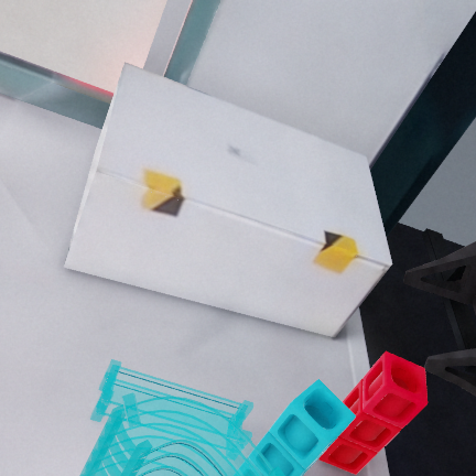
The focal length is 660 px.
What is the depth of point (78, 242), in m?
0.686
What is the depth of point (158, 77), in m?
0.809
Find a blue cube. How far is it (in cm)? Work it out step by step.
Pixel: (300, 439)
Opposite edges: (285, 448), (337, 397)
Size in the image = sqrt((337 - 285)**2 + (448 - 397)**2) = 73 px
Actual size ~ 6.0 cm
Distance = focal length * actual size / size in the image = 660 * 6.0 / 73 = 54.2 cm
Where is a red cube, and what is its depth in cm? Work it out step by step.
Pixel: (399, 380)
Opposite edges: (363, 377), (427, 404)
Size in the image = sqrt((427 - 363)**2 + (404 - 377)**2) = 69 px
Actual size ~ 6.9 cm
Distance = focal length * actual size / size in the image = 660 * 6.9 / 69 = 66.0 cm
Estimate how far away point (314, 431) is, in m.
0.521
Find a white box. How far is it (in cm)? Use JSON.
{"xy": [180, 193], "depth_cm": 65.8}
